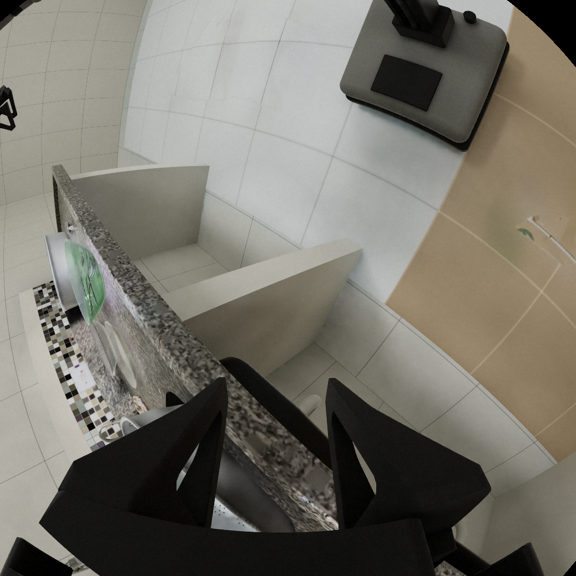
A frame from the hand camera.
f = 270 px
real distance point (314,422) to the clear plate at pixel (114,342) = 83.4 cm.
real distance point (358,89) to the green plate at pixel (93,302) = 101.1 cm.
real distance point (263,300) to point (380,74) = 81.8 cm.
real distance point (188,436) to point (109,207) = 152.4 cm.
the green plate at pixel (93,302) depth (from camera) = 53.0 cm.
the clear plate at pixel (114,342) observed depth = 67.7 cm.
